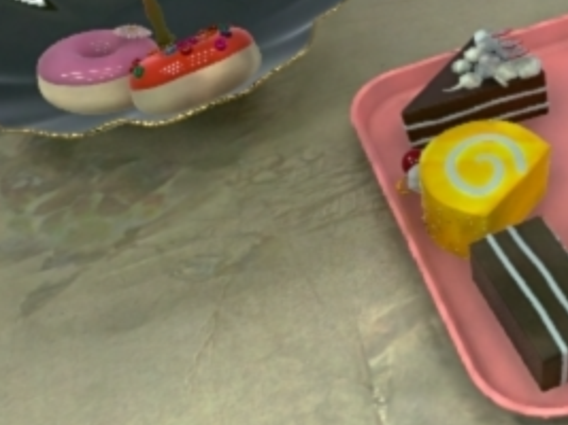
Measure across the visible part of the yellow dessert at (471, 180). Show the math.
Real size ≈ 6.1 cm
Edge pixels: (421, 217), (535, 136)
Apparent size = √((535 − 421)² + (217 − 136)²) = 140 px
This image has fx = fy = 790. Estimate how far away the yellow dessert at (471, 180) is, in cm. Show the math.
Depth = focal length × real size / apparent size = 790 × 6.1 / 140 = 34.4 cm
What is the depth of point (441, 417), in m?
0.31
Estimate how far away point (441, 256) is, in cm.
35.6
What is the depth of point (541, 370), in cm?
29.7
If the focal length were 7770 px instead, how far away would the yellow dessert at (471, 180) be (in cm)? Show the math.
Depth = focal length × real size / apparent size = 7770 × 6.1 / 140 = 338.6 cm
